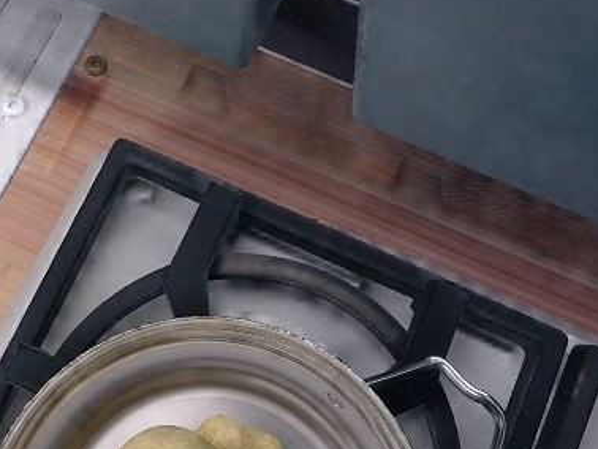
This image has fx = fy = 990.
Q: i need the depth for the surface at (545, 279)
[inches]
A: roughly 11.7in
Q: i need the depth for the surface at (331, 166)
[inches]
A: roughly 11.9in
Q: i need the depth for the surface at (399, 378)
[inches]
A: roughly 9.0in
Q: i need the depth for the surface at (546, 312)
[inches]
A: roughly 11.6in
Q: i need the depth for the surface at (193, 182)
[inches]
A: roughly 10.7in
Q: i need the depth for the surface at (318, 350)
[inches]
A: roughly 8.7in
